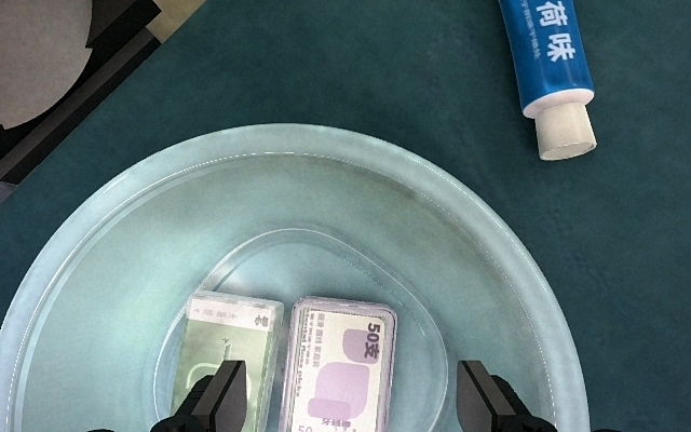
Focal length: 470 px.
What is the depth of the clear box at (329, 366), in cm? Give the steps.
Physical size ≈ 5.8 cm
Opposite edges: (285, 362), (392, 372)
Size in the image = √((392 - 285)² + (372 - 362)²) = 107 px
Distance = focal length · physical size / size in the image = 470 · 5.8 / 107 = 25.5 cm
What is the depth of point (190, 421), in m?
0.119
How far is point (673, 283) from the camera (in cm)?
27.1
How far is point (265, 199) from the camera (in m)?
0.255
